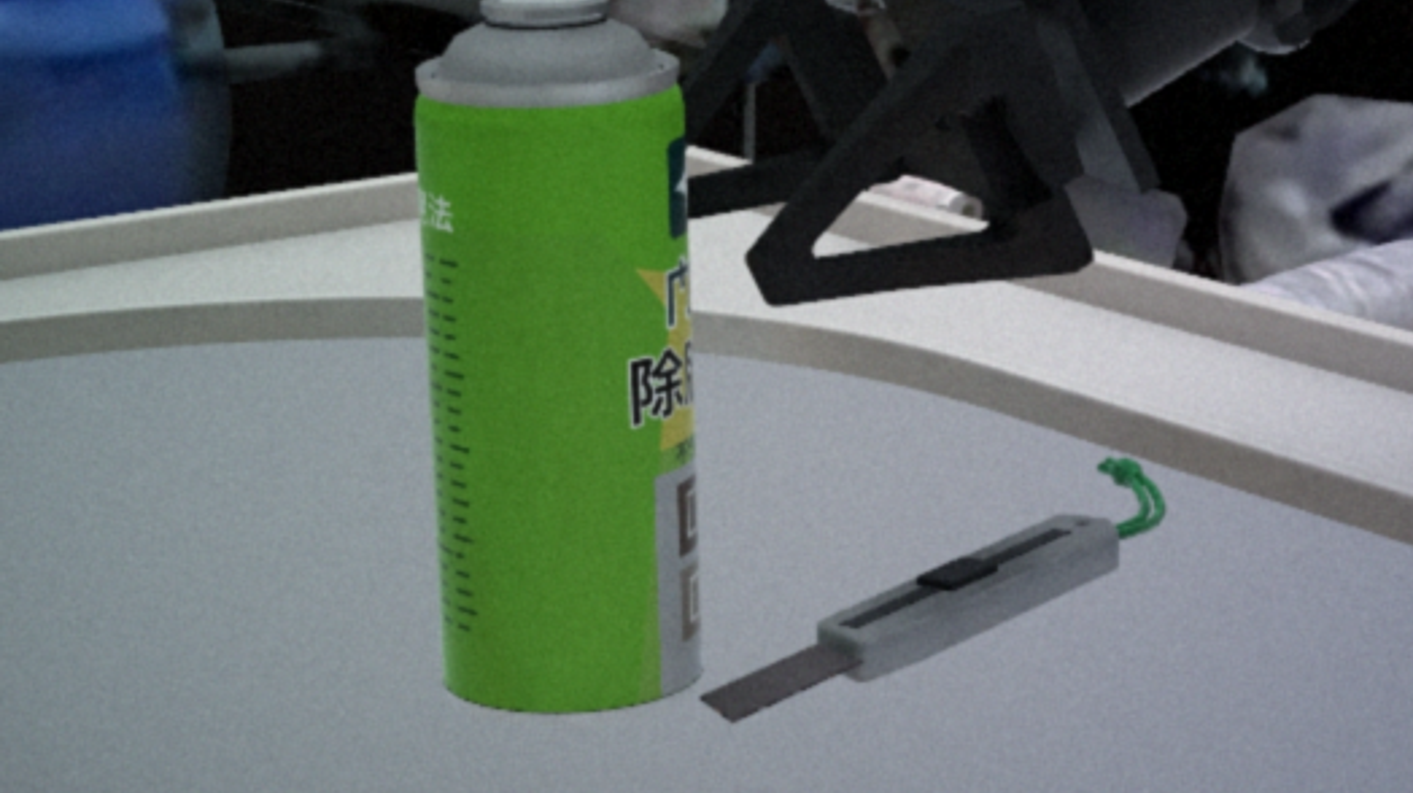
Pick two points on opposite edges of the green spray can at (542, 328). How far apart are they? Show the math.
True span: about 6.4 cm
Opposite edges: (426, 333), (690, 323)
Span in the image = sqrt((690 - 426)^2 + (333 - 323)^2) = 264 px
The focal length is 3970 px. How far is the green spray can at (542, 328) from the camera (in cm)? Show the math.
Depth = focal length * true span / span in the image = 3970 * 6.4 / 264 = 96.2 cm
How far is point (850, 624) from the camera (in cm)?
99.8
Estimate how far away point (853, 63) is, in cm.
104.5
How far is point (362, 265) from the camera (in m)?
1.470
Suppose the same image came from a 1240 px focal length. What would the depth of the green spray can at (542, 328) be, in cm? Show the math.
Depth = focal length * true span / span in the image = 1240 * 6.4 / 264 = 30.1 cm
